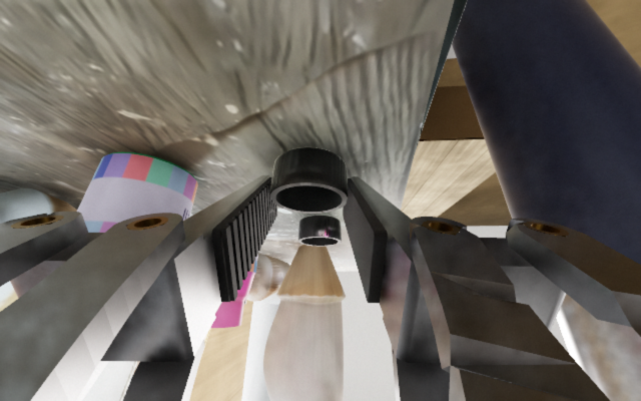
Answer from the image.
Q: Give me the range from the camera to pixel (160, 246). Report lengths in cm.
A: 3.3 centimetres
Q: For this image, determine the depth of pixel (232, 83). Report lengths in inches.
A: 2.6 inches
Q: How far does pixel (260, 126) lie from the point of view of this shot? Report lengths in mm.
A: 83 millimetres
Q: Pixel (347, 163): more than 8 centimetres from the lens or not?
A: yes
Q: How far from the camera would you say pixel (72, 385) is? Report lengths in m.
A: 0.017 metres
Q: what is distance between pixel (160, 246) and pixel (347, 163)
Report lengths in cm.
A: 8.5 centimetres
